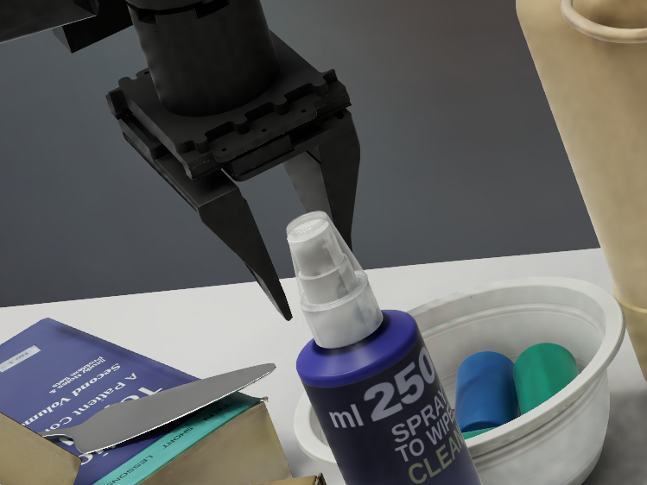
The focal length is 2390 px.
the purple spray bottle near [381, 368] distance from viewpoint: 91.6 centimetres
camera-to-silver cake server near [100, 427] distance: 117.9 centimetres
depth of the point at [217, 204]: 105.2 centimetres
